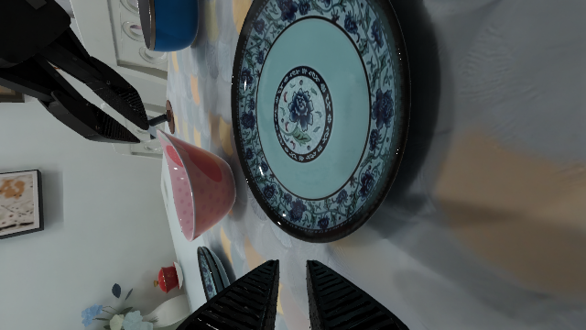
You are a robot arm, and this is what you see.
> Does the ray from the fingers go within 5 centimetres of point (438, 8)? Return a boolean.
false
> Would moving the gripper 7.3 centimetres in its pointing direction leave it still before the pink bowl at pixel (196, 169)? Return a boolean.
true
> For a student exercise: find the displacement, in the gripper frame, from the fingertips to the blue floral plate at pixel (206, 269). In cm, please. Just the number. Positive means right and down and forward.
[-18.4, +26.3, +30.7]
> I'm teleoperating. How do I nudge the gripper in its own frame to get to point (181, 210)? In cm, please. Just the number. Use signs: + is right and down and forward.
[-17.1, +8.2, +22.1]
